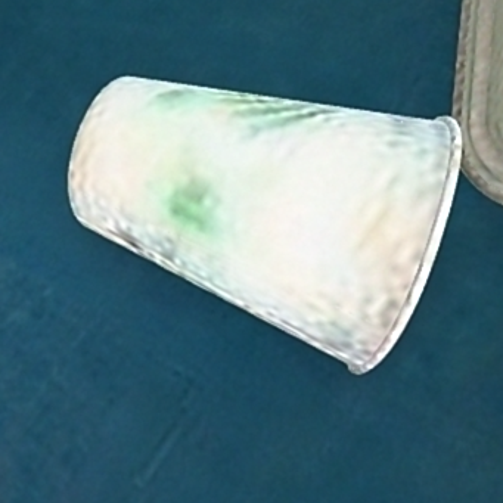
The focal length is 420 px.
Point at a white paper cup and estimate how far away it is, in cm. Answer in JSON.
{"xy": [332, 279], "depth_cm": 9.2}
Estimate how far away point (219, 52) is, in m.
0.177
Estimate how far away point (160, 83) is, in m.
0.124
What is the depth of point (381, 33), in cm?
17.5
